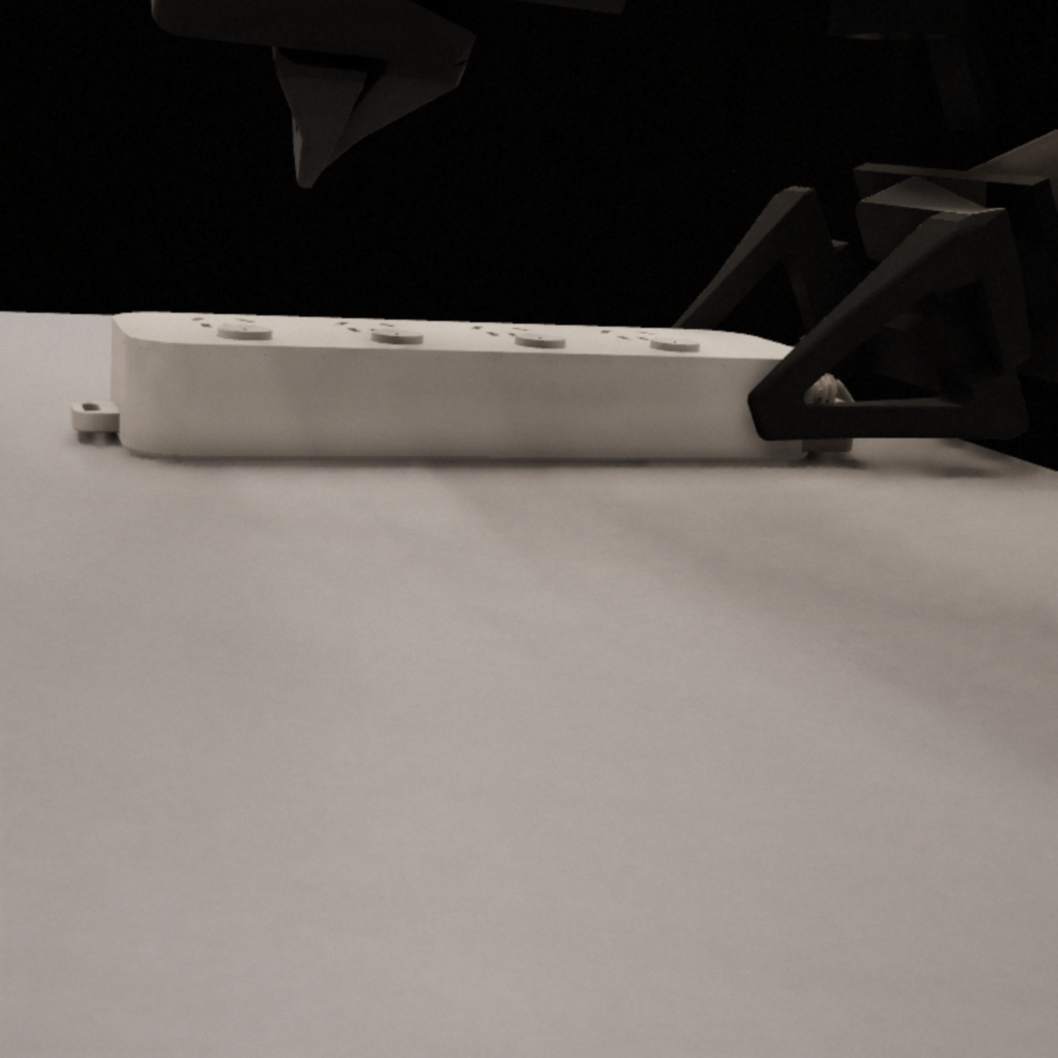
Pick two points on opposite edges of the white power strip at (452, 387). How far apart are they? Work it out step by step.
Real size ≈ 18.0 cm
Edge pixels: (110, 386), (754, 388)
Apparent size = √((754 - 110)² + (388 - 386)²) = 644 px
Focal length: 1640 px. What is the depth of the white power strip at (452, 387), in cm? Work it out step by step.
Distance = focal length × real size / apparent size = 1640 × 18.0 / 644 = 45.8 cm
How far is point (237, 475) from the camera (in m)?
0.413
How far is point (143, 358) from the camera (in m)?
0.420
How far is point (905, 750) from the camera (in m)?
0.252
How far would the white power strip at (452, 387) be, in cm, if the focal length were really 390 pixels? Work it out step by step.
Distance = focal length × real size / apparent size = 390 × 18.0 / 644 = 10.9 cm
